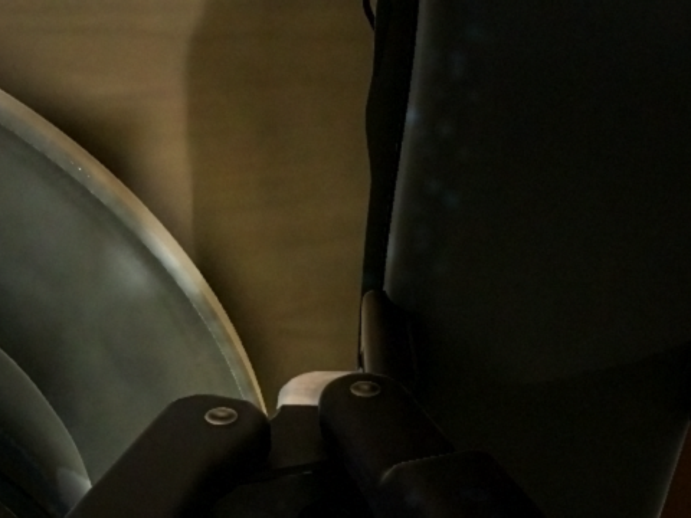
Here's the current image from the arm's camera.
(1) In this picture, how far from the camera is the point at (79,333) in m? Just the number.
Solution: 0.232
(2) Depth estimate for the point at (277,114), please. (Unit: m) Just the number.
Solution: 0.206
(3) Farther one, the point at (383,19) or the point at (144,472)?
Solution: point at (383,19)
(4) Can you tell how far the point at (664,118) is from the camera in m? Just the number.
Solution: 0.124
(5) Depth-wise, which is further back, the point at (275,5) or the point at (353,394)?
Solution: point at (275,5)
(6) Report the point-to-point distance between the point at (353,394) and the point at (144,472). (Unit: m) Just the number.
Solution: 0.028
